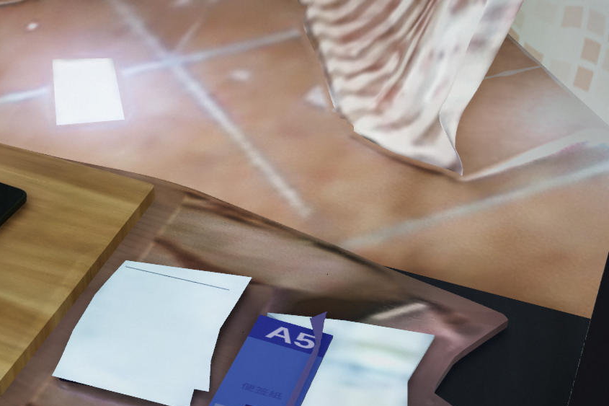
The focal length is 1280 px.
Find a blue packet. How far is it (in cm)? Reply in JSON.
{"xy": [273, 363], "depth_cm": 106.5}
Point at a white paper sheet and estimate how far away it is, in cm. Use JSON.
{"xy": [171, 343], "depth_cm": 107.7}
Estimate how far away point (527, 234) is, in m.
1.973
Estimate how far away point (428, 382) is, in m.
1.063
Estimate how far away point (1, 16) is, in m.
2.455
